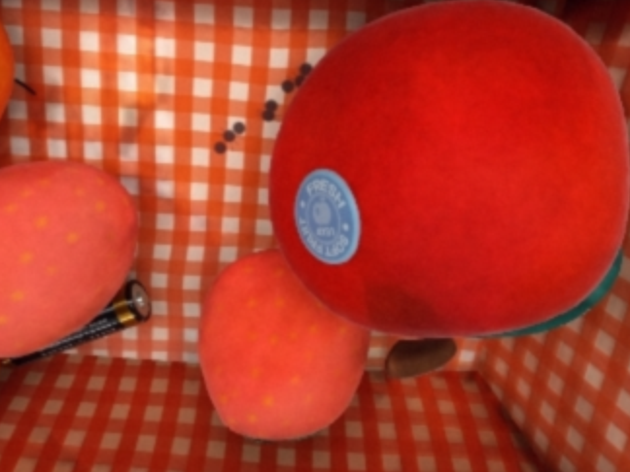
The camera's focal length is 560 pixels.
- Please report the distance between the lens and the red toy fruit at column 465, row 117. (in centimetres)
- The z-distance from the camera to the red toy fruit at column 465, row 117 is 9.9 centimetres.
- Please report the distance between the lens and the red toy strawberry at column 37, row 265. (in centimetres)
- The z-distance from the camera to the red toy strawberry at column 37, row 265 is 13.3 centimetres.
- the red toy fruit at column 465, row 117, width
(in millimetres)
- Side to side, the width of the red toy fruit at column 465, row 117 is about 74 millimetres.
